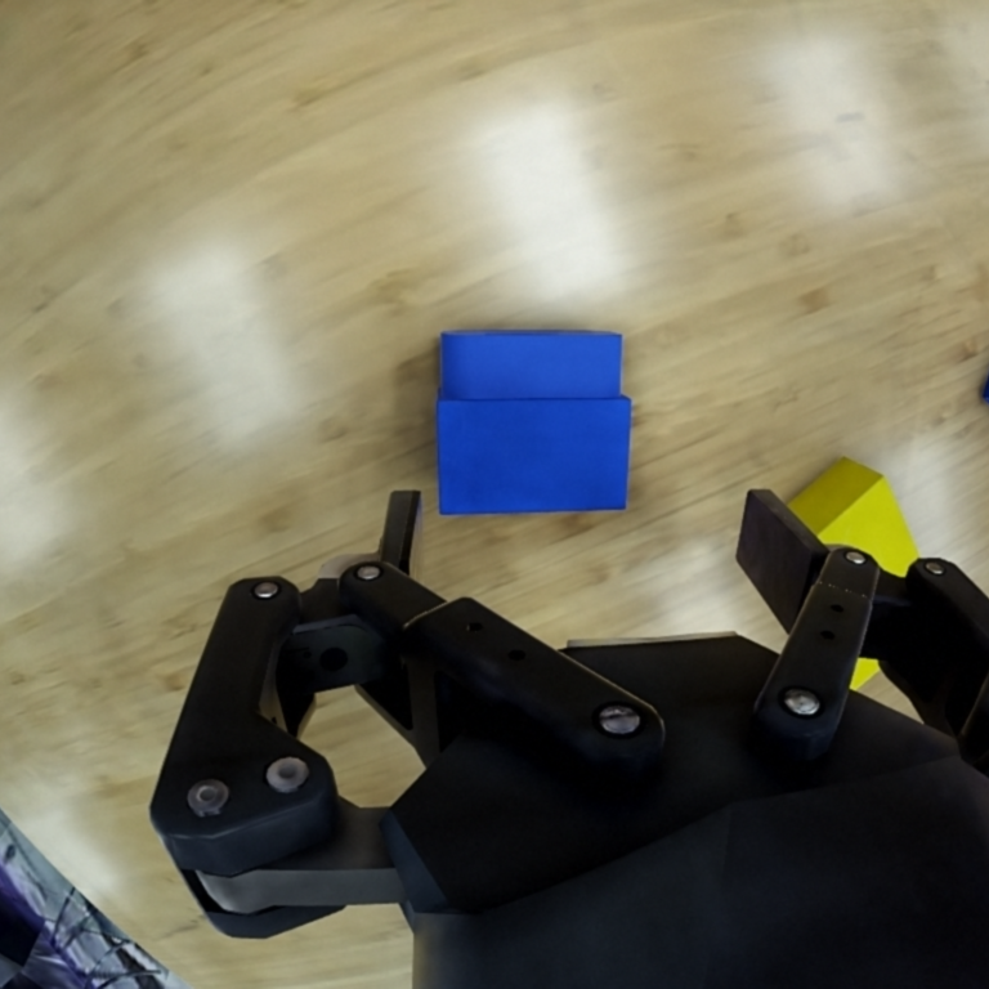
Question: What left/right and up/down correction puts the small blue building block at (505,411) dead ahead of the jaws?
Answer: 19 mm left, then 16 mm up

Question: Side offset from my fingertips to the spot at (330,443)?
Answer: 83 mm left

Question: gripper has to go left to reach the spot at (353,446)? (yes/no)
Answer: yes

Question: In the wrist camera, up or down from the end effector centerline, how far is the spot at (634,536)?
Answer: 44 mm down

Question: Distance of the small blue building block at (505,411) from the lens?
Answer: 200 mm

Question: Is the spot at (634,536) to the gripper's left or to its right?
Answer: right

